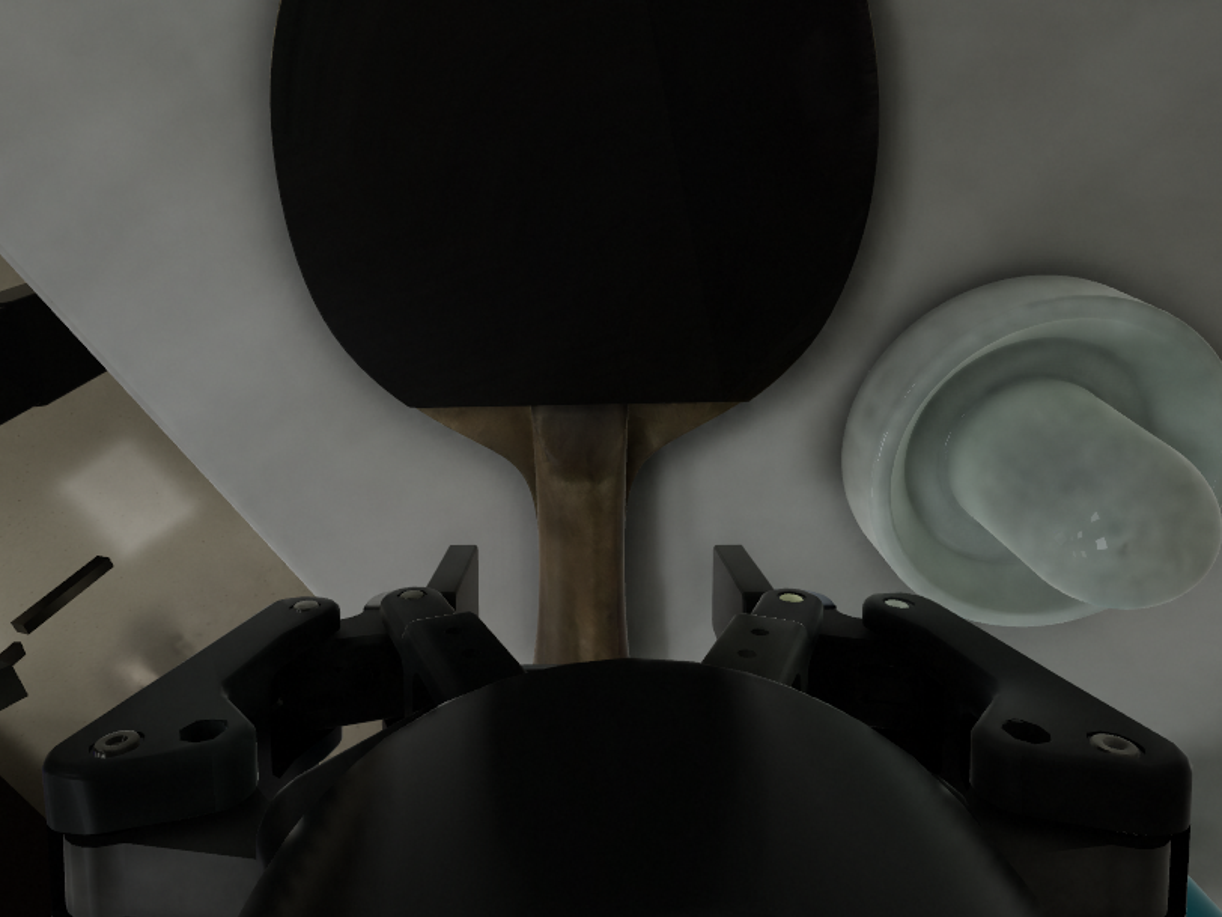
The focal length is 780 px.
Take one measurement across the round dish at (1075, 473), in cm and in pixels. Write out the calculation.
Real size: about 10.2 cm
Edges: (1041, 275), (1041, 626)
Size in pixels = 626 - 275 = 351 px
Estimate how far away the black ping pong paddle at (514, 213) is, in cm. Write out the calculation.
Real size: about 15.1 cm
Edges: (283, 213), (867, 213)
Size in pixels = 867 - 283 = 584 px
Depth = focal length * real size / size in pixels = 780 * 15.1 / 584 = 20.2 cm
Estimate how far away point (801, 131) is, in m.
0.195
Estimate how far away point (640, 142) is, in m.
0.196
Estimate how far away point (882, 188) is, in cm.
21.0
